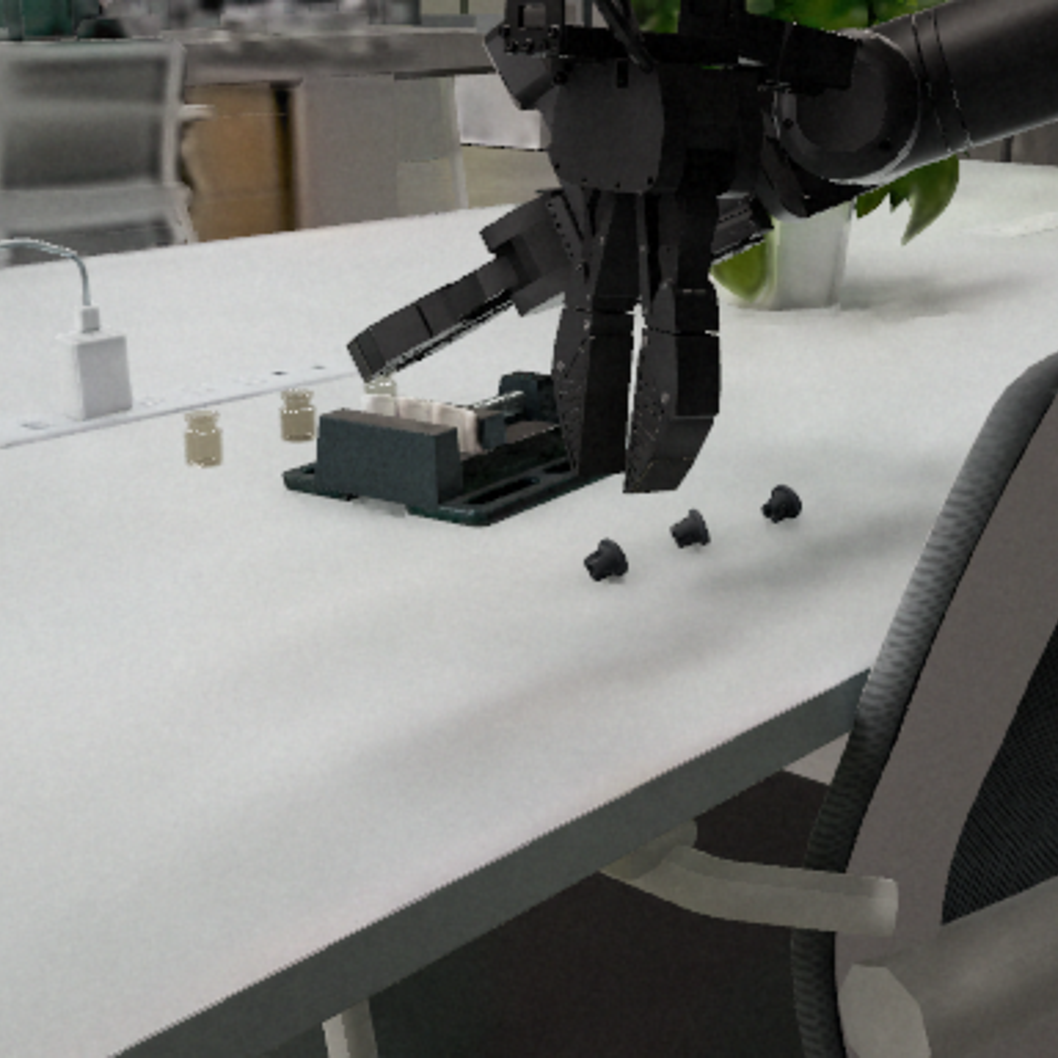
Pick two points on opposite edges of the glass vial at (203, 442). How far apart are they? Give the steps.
True size: about 3.2 cm
Endpoints: (203, 411), (203, 467)
Size in pixels = 467 - 411 = 56 px
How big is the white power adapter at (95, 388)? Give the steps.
True size: about 5.2 cm
Endpoints: (90, 333), (99, 418)
Size in pixels = sqrt((99 - 90)^2 + (418 - 333)^2) = 85 px
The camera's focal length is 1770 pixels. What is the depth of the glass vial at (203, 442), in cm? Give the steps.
Depth = focal length * true size / size in pixels = 1770 * 3.2 / 56 = 101.1 cm
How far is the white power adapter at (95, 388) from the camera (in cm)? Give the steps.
Depth = focal length * true size / size in pixels = 1770 * 5.2 / 85 = 108.3 cm
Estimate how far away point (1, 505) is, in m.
0.92
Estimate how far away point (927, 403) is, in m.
1.16
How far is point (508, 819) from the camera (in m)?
0.58
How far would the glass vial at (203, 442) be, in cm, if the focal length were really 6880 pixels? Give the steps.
Depth = focal length * true size / size in pixels = 6880 * 3.2 / 56 = 393.1 cm
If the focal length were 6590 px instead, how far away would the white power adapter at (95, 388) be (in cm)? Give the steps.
Depth = focal length * true size / size in pixels = 6590 * 5.2 / 85 = 403.2 cm
